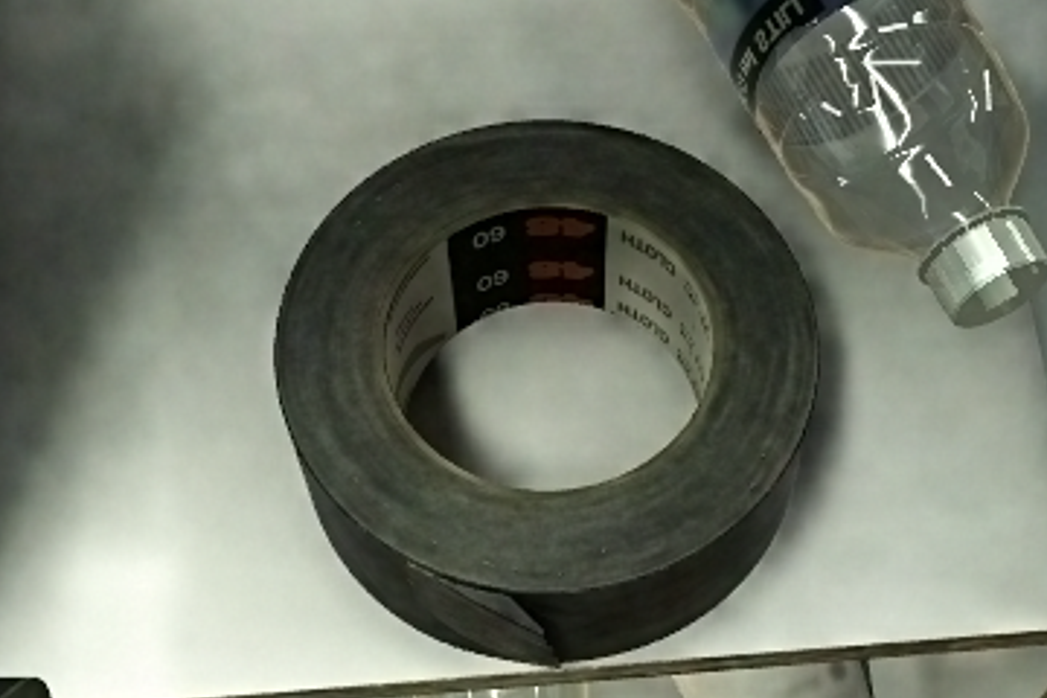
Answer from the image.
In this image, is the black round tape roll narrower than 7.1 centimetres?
no
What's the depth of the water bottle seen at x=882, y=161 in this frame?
~42.3 centimetres
